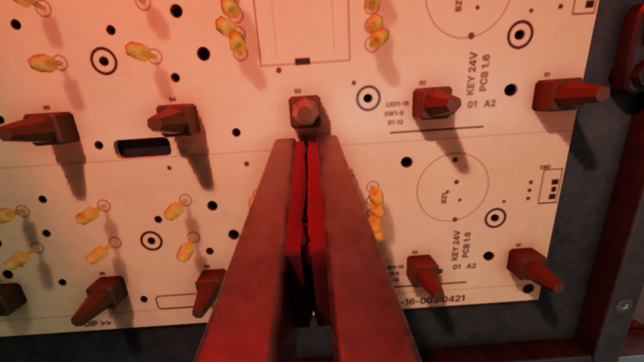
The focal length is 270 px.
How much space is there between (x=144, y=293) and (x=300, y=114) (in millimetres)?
82

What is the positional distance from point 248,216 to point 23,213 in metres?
0.09

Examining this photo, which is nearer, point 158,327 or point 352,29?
point 352,29

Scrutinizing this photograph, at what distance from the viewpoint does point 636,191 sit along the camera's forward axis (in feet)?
0.27

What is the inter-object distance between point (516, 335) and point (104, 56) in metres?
0.16

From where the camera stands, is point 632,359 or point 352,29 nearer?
point 352,29

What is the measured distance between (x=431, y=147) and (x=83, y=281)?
0.12 metres

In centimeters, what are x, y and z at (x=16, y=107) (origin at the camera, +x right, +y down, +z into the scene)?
(-8.3, -2.0, 7.1)

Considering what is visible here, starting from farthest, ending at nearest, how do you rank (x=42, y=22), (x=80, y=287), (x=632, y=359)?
(x=632, y=359), (x=80, y=287), (x=42, y=22)

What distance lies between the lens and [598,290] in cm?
9.4

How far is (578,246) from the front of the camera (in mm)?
94

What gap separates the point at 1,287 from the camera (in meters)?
0.09

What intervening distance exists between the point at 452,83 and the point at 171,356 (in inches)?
5.27

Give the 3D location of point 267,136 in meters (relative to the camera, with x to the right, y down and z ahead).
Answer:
(-0.016, -0.013, 0.077)

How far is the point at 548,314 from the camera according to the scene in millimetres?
102

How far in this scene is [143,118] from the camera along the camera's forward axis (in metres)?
0.07

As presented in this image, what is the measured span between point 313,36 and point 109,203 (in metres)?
0.08

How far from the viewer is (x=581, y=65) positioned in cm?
7.5

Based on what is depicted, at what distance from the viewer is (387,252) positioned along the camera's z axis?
0.293ft

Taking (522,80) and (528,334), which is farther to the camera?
(528,334)

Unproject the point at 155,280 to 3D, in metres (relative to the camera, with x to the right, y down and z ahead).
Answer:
(-0.055, 0.033, 0.089)

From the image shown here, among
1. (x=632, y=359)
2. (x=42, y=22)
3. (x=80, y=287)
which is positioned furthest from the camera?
(x=632, y=359)

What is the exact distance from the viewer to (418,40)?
2.80 inches
